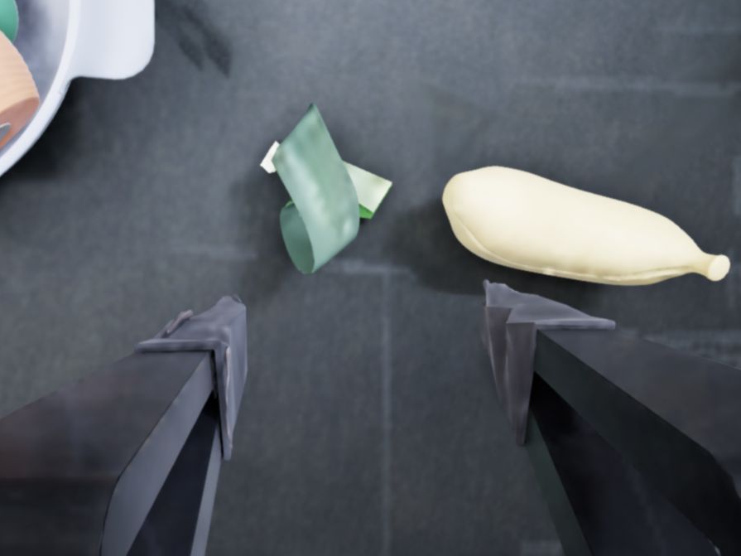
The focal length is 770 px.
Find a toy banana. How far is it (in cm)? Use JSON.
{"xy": [574, 248], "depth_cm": 25.7}
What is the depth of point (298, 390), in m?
0.278
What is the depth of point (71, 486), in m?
0.074
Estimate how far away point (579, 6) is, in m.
0.282
